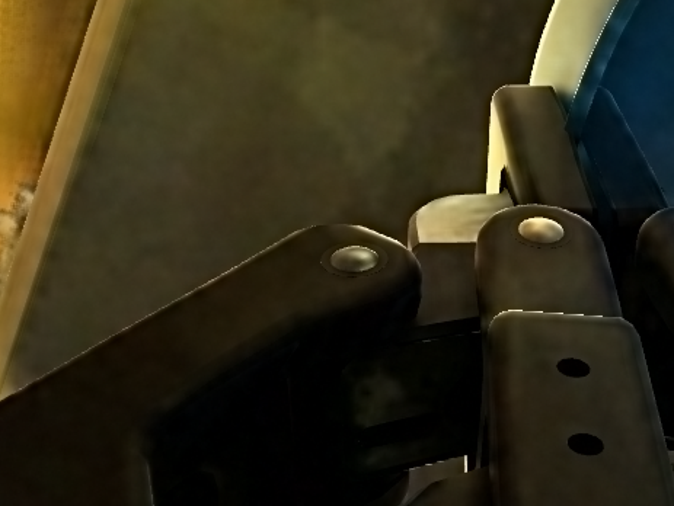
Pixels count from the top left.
Q1. I want to know how far the spot at pixel [341, 253] is from the camera. [mm] Digits only.
A1. 120

Q2. Which of the spot at pixel [552, 86] and the spot at pixel [430, 298] is the camera farther from?
A2. spot at pixel [552, 86]

Q3. is the spot at pixel [508, 121] further away than 70 millimetres from cam
A3. Yes.

Q4. In terms of depth, which comes first from the camera: the spot at pixel [319, 482] or the spot at pixel [574, 340]?
A4. spot at pixel [574, 340]

Q5. What's the depth of the spot at pixel [581, 316] in this frame? [mm] Digits only.
A5. 103

Q6. Based on this photo, what's the distance between the spot at pixel [508, 121] and the spot at pixel [581, 316]? [mm] Digits only.
A6. 55

